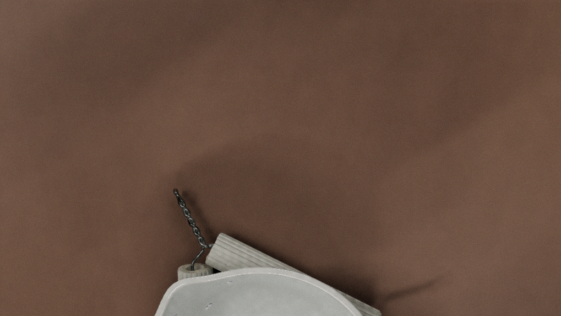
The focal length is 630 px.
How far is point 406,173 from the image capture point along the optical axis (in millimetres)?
189

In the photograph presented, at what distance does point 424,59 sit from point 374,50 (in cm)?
1.5

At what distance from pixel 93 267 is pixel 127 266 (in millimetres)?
11

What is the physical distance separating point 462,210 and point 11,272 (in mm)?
143

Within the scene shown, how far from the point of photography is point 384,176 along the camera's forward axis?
18.9cm

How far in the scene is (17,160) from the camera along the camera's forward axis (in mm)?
194

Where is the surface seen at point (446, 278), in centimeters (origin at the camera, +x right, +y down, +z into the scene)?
(5.1, 3.7, 19.2)

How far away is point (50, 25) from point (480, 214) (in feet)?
0.47

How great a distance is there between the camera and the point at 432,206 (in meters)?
0.19

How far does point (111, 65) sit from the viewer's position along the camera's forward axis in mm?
189

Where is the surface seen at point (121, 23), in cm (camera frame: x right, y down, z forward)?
(-4.8, -4.0, 18.8)

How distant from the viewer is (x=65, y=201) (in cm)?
19.5

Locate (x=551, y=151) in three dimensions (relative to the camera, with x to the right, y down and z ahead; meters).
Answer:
(0.081, -0.002, 0.186)

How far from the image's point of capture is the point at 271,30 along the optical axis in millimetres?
186

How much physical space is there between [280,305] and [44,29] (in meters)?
0.11

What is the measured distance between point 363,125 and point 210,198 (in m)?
0.05

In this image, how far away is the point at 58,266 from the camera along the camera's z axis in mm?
198

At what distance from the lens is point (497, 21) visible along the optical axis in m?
0.18
